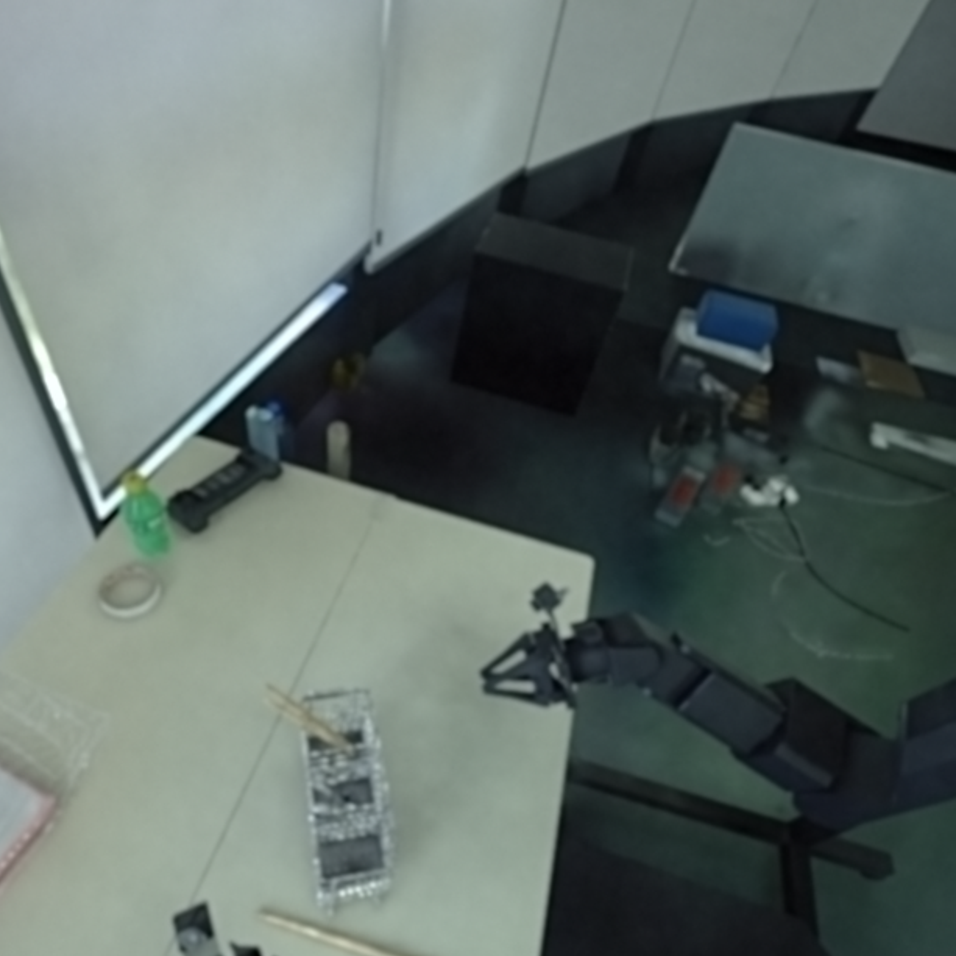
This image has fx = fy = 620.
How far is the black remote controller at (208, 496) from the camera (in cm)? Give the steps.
Real size ≈ 20.8 cm
Edges: (174, 521), (268, 455)
Apparent size = √((268 - 174)² + (521 - 455)²) = 115 px
Depth = focal length · real size / apparent size = 620 · 20.8 / 115 = 112.1 cm
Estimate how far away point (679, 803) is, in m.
1.535
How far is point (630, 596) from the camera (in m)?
2.068
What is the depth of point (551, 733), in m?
0.896
